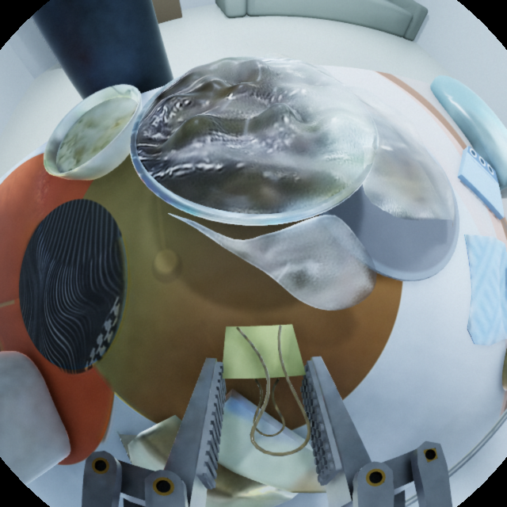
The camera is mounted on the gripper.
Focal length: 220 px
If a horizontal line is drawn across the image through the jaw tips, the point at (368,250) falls above it.
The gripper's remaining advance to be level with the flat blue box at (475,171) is 5.3 inches.
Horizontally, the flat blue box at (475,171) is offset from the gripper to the right.
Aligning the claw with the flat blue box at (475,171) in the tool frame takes 11.8 inches to the right and 5.5 inches up.
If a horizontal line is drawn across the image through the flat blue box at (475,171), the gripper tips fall below it.
